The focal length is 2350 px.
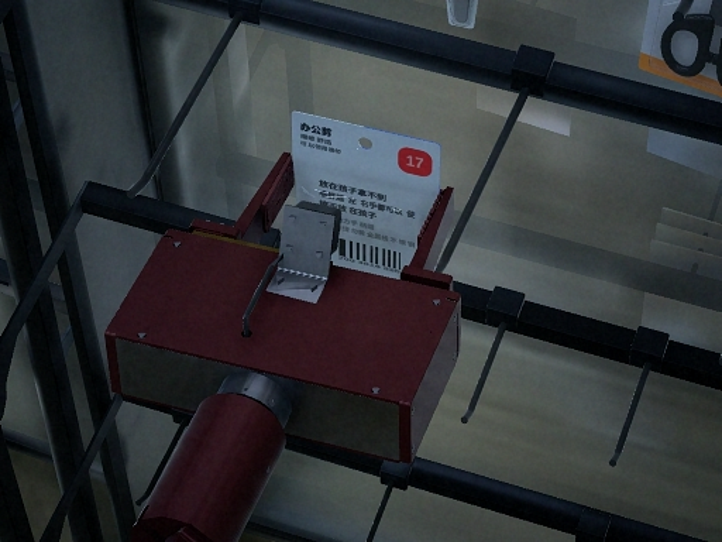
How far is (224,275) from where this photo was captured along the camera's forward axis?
1.199 metres

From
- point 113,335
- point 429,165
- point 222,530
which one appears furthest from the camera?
point 429,165

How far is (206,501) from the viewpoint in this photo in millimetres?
1087

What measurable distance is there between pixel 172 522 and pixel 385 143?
0.271 metres

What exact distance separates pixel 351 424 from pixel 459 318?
3.32 inches

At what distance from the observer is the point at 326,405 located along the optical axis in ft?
3.773

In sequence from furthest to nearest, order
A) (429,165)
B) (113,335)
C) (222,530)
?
1. (429,165)
2. (113,335)
3. (222,530)

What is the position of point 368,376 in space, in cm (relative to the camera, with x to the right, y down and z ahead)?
(0.4, 5.1, 114.4)

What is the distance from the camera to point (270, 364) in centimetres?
115.1

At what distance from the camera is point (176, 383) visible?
3.860 feet

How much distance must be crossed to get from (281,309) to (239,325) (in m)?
0.023

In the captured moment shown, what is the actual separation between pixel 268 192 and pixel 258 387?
153mm

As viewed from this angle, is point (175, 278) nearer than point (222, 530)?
No

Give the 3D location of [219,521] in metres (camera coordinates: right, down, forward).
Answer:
(-0.066, 0.116, 1.086)

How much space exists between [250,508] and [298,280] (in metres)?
0.137

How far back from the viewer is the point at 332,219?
118.1 cm

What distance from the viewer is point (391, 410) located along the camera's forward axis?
3.728 feet

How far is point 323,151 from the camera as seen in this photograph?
127.0cm

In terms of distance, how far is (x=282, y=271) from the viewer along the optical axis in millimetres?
1197

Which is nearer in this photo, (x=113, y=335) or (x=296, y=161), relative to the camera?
(x=113, y=335)

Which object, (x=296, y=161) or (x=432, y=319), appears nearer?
(x=432, y=319)

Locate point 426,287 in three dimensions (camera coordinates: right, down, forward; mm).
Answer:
(33, 8, 1190)
